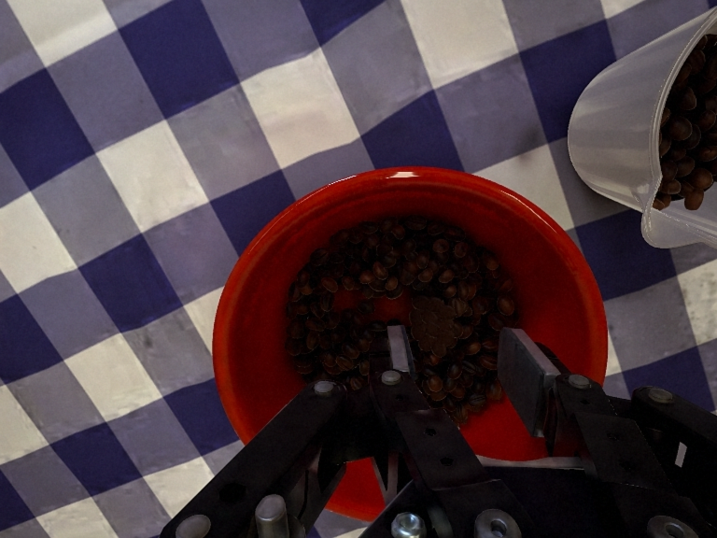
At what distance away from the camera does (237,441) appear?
0.850 ft

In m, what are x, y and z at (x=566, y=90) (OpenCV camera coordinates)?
(0.096, -0.083, 0.202)

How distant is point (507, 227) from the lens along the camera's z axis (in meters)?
0.183

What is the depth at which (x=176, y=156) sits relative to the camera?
21.5 cm

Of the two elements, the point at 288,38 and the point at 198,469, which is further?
the point at 198,469

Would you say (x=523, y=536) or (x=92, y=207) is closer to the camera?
(x=523, y=536)

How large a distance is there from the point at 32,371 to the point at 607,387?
12.82 inches

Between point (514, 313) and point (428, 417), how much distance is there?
134mm

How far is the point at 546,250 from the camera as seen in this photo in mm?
172

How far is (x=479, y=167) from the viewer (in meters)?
0.212

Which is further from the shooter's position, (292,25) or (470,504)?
(292,25)

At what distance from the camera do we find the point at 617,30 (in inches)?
7.65

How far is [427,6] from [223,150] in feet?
0.377

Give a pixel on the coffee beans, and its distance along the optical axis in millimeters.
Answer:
(679, 123), 168 millimeters

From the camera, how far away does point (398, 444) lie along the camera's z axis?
0.094 meters

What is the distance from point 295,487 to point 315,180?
0.502ft

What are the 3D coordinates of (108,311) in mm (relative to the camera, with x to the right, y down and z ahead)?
(-137, 23, 239)

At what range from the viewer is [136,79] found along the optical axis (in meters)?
0.206

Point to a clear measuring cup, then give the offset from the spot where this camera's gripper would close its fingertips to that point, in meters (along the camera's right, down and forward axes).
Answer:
[597, 156], offset (0.058, -0.074, 0.004)
